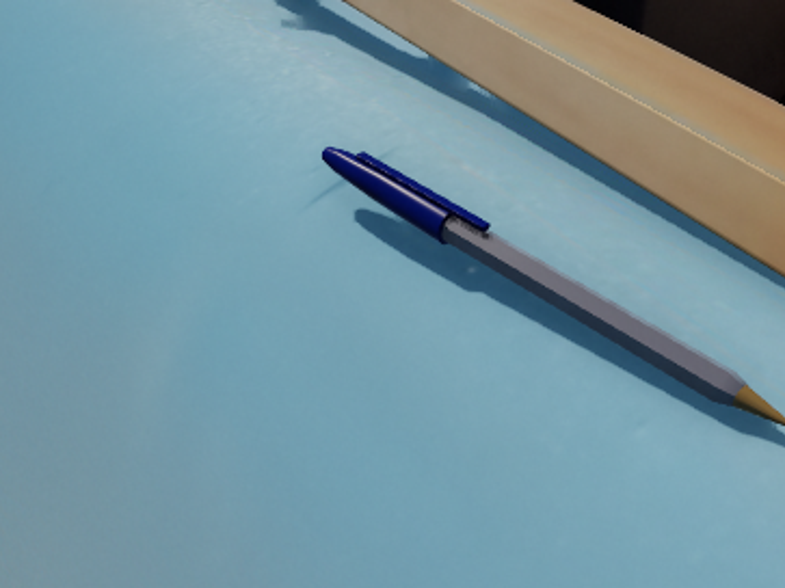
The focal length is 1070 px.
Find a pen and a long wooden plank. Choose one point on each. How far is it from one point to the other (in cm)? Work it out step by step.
Pen: at (366, 169), depth ≈ 29.2 cm
Long wooden plank: at (632, 85), depth ≈ 28.9 cm
Difference in the image plane ≈ 7.5 cm
Depth difference = 29.2 - 28.9 = 0.3 cm
Distance = sqrt(difference in the image plane^2 + depth difference^2) = sqrt(7.5^2 + 0.3^2) = 7.5 cm
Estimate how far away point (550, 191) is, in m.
0.299
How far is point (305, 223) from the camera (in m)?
0.312
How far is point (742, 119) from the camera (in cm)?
27.4
